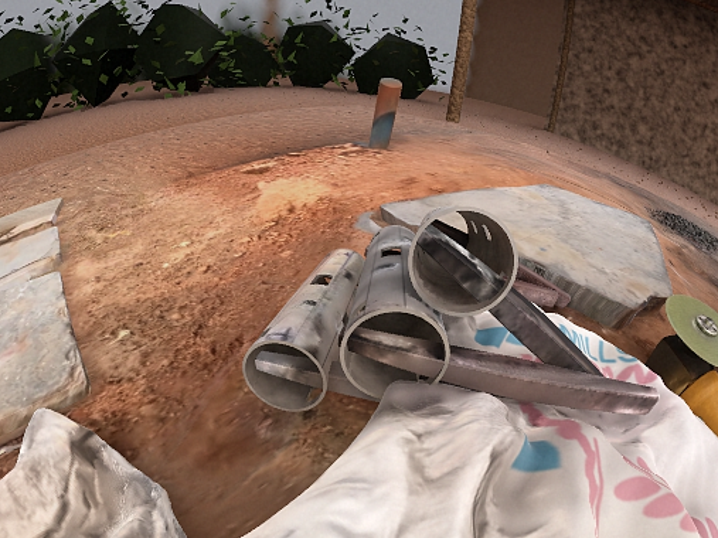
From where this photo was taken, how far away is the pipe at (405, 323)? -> It's 11.2 inches away.
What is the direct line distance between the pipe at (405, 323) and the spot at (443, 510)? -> Straight line: 7.5 inches.
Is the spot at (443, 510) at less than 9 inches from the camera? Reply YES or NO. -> YES.
